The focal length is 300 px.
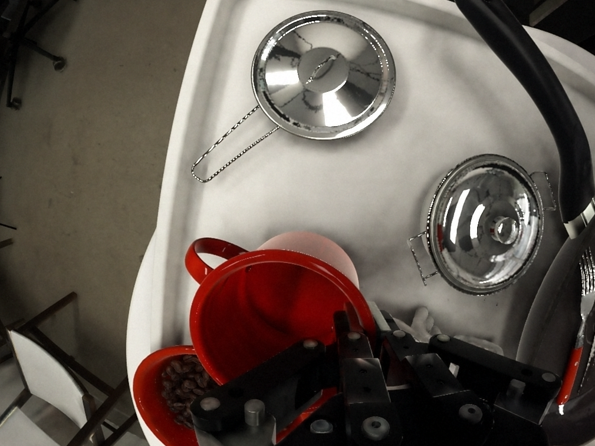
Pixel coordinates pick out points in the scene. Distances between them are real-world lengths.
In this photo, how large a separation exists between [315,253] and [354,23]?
0.160 m

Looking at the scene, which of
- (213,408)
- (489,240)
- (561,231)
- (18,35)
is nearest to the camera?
(213,408)

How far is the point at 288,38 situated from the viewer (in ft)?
0.605

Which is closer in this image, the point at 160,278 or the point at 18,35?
the point at 160,278

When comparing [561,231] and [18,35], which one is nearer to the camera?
[561,231]

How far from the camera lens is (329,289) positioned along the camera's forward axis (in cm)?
20.3

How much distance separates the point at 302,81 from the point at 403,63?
8.6cm

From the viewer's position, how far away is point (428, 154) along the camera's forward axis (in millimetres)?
210

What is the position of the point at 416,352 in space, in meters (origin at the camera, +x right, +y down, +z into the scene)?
(0.045, 0.049, 0.101)

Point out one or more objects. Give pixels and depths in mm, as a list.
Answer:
- silver pot (434, 187): 199 mm
- red-handled fork (584, 311): 189 mm
- chair (75, 400): 741 mm
- small silver pan (232, 161): 204 mm
- silver lid (480, 225): 166 mm

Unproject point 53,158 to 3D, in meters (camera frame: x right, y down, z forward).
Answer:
(-1.138, -0.304, 1.059)

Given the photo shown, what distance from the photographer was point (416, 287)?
22.4cm

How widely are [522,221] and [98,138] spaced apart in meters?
1.339

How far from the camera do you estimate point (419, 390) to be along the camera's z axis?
0.077 meters

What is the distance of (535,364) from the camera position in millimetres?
216

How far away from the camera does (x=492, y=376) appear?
0.272 ft

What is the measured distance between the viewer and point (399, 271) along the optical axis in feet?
0.736

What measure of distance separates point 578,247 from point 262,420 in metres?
0.241
